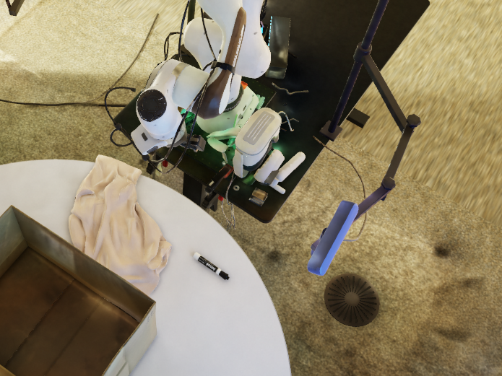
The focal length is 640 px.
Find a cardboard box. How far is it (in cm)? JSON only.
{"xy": [29, 273], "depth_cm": 181.7}
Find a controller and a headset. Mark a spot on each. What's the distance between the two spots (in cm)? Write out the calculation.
Controller: at (268, 173), depth ~ 193.7 cm
Headset: at (249, 136), depth ~ 180.5 cm
Offset in the image plane ~ 12.7 cm
Depth offset = 193.7 - 180.5 = 13.2 cm
Straight-line distance = sqrt(offset in the image plane**2 + depth offset**2) = sqrt(12.7**2 + 13.2**2) = 18.3 cm
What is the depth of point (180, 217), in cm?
193.3
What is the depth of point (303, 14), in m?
2.355
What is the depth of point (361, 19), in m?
2.348
